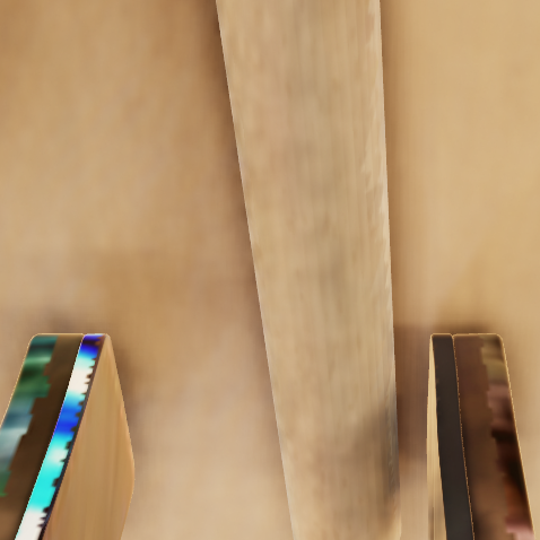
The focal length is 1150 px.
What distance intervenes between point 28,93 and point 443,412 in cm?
4.6

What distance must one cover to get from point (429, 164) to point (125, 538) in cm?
6.7

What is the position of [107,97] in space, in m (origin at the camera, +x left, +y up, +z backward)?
(0.014, 0.015, -0.101)

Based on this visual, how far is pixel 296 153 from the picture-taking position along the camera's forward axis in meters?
0.083

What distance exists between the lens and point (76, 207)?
11.0 centimetres

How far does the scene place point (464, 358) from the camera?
4.10 inches

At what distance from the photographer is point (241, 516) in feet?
0.440

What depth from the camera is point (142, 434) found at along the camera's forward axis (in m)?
0.128

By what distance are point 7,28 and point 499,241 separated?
46mm

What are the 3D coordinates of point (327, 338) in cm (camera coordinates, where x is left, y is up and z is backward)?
(-0.5, -0.6, -9.6)

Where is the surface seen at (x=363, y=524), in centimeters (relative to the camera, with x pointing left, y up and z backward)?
(-0.9, -2.5, -11.3)

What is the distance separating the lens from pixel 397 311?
0.360 ft

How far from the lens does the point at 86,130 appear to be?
10.4cm

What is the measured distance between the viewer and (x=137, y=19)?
0.096 m

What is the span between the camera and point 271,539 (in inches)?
5.34
